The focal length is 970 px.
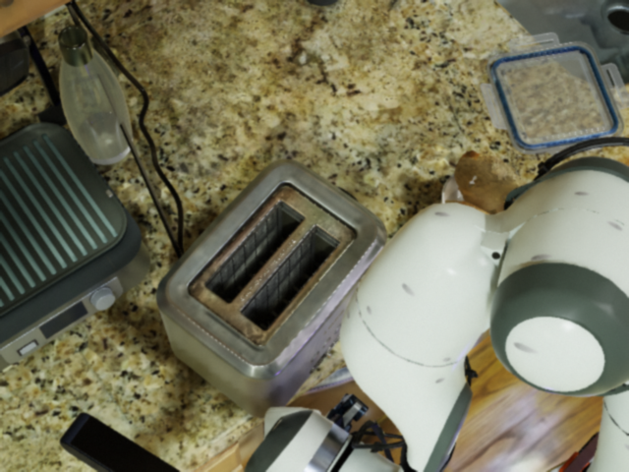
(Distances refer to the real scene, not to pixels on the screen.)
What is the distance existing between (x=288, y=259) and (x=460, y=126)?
43.7 centimetres

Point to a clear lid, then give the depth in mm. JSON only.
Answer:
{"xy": [582, 94], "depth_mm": 1495}

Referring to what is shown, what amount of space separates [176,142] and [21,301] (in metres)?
0.35

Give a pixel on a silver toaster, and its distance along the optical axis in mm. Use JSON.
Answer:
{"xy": [293, 251], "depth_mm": 1171}

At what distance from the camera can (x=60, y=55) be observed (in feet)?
4.83

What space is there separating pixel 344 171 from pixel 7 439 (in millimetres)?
595

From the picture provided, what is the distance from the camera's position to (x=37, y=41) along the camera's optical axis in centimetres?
141.8

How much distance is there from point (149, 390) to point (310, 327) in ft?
0.93

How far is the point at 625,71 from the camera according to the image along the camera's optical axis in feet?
6.00

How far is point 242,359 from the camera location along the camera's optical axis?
109.7 centimetres

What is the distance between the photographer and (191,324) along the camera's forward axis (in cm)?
111.6

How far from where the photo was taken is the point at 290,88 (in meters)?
1.49

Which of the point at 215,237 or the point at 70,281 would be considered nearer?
the point at 215,237

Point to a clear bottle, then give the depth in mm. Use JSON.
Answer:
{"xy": [99, 114], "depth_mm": 1299}

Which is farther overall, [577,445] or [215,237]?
[577,445]

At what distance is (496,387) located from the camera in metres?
2.24

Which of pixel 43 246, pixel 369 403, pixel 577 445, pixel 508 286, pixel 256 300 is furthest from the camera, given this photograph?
pixel 577 445

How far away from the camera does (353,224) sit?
1.18 m

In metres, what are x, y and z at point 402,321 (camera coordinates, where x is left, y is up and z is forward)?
(-0.070, -0.067, 0.768)

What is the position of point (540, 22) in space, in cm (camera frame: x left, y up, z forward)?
(-43.7, 41.4, 187.2)
